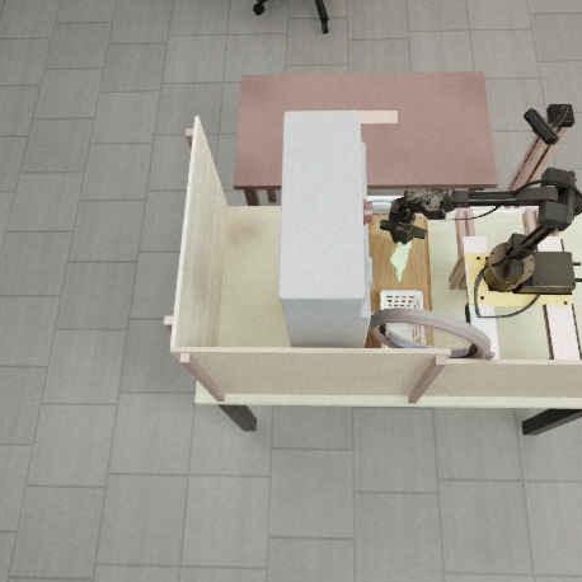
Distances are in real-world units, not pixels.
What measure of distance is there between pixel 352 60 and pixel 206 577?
2.355 metres

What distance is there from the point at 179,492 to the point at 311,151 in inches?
60.63

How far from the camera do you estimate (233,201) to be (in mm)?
2565

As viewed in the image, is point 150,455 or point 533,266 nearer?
point 533,266

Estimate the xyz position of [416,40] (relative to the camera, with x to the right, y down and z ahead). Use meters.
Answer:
(0.625, -1.251, 2.840)

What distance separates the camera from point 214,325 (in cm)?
151.2

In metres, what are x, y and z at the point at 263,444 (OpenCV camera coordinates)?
(-0.102, 0.576, 2.174)

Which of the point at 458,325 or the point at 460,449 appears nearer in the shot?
the point at 458,325

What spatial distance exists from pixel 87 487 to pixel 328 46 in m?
2.277

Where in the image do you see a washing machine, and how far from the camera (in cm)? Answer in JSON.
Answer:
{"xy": [333, 248], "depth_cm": 96.8}

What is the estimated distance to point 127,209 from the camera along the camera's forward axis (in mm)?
2584

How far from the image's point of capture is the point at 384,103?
181.2cm

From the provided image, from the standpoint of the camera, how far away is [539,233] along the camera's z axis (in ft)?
3.603

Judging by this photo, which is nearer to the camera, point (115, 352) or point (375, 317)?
point (375, 317)

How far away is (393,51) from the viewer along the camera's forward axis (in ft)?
9.257

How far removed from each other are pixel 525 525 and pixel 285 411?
3.092 feet

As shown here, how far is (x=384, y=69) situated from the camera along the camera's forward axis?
2785mm

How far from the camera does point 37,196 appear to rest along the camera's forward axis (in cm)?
263.7
